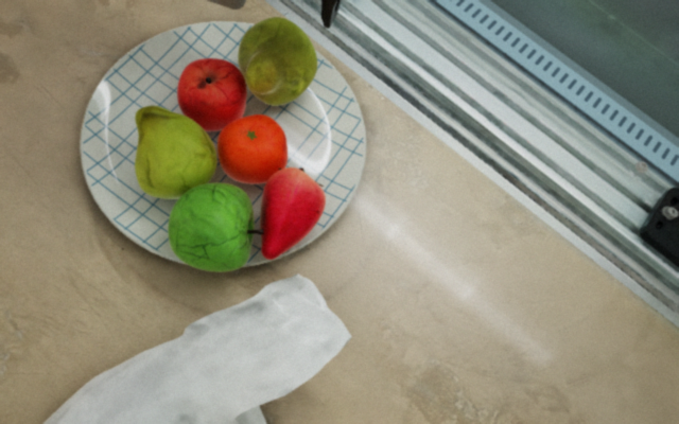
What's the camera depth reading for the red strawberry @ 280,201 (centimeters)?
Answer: 40.7 centimetres
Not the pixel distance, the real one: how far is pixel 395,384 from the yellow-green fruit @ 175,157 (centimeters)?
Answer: 25.3 centimetres
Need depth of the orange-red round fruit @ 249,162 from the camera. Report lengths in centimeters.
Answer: 42.8 centimetres
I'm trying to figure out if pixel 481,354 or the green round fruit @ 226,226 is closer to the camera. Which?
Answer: The green round fruit @ 226,226
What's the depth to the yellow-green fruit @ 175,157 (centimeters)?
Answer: 40.5 centimetres
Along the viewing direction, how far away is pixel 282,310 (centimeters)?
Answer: 36.0 centimetres
